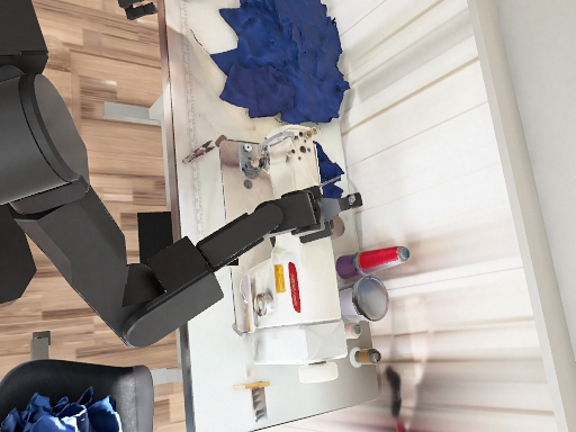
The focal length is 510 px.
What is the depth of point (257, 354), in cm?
118.0
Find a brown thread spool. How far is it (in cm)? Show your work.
Position in the image: (363, 353)
Endpoints: (354, 356), (381, 356)
Apparent span = 381 - 354 = 27 px
True span ≈ 7.2 cm
Depth = focal length × true span / apparent span = 510 × 7.2 / 27 = 136.0 cm
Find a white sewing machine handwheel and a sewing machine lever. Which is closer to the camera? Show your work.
White sewing machine handwheel: at (324, 368), depth ≈ 105.0 cm
Sewing machine lever: at (250, 317), depth ≈ 116.1 cm
Depths: 105.0 < 116.1
Answer: white sewing machine handwheel
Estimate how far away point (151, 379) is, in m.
1.36
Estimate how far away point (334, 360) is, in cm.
132.9
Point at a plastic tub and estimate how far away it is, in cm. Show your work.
Position in the image: (358, 305)
Endpoints: (363, 276), (363, 320)
Apparent span = 320 - 276 = 44 px
True span ≈ 11.1 cm
Depth = focal length × true span / apparent span = 510 × 11.1 / 44 = 128.7 cm
